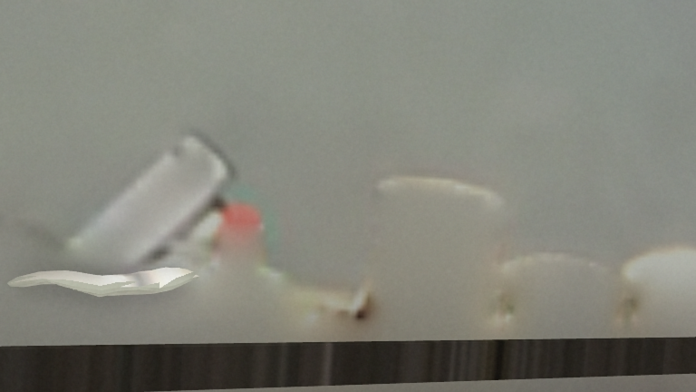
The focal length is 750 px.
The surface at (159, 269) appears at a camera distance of 27.6 cm.
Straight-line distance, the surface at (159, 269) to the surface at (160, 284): 1.1 cm.
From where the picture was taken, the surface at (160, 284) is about 26.7 cm away.
